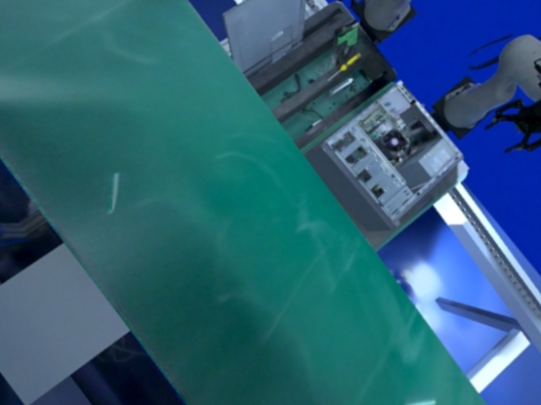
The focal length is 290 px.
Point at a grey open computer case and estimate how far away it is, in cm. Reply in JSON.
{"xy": [365, 158], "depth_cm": 98.5}
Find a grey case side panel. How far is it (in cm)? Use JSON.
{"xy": [256, 42], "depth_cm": 104.4}
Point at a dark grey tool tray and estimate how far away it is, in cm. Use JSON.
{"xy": [372, 58], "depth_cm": 120.5}
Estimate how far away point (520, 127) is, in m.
0.81
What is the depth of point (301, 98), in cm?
113.8
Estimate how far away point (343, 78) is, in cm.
126.2
